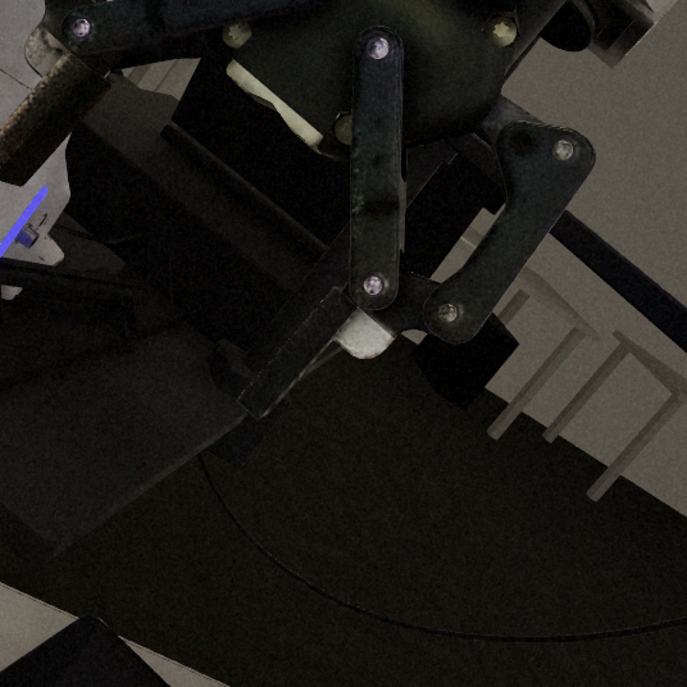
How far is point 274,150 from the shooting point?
1.290 metres

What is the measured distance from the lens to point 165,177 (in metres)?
1.182

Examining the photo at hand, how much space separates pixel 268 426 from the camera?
1086mm

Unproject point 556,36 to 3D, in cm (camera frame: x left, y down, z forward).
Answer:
(-6.7, -9.6, 37.4)

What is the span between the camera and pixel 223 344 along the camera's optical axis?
42.94 inches

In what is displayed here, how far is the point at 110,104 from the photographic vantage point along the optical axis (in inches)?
51.38

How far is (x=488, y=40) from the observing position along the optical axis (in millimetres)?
293

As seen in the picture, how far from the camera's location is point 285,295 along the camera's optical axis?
3.704 feet

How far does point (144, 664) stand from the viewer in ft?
1.134

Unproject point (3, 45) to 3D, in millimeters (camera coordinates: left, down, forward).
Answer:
(225, -197, 777)

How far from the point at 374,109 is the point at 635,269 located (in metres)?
0.521

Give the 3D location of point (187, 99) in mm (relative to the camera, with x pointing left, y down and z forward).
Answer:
(172, -269, 1310)

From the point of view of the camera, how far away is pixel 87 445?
797 mm
